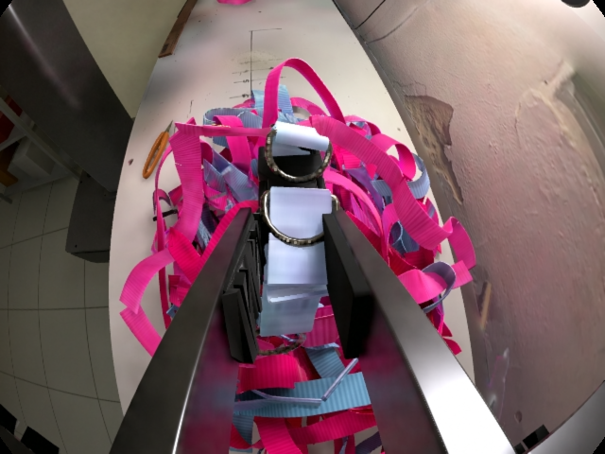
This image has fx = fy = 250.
### Which object lies further away from the lens, the wooden ruler near (x=176, y=28) or the spot at (x=292, y=61)?
wooden ruler near (x=176, y=28)

### Estimate the camera's range to the small orange handled scissors near (x=164, y=141). Measure in metres. Number only.
0.32

### Can you tell how far the spot at (x=72, y=82) is from the camera? Measure in metres. Number only.
0.29

### Which one is farther, camera-wise: the spot at (x=321, y=220) or the spot at (x=264, y=380)?
spot at (x=264, y=380)

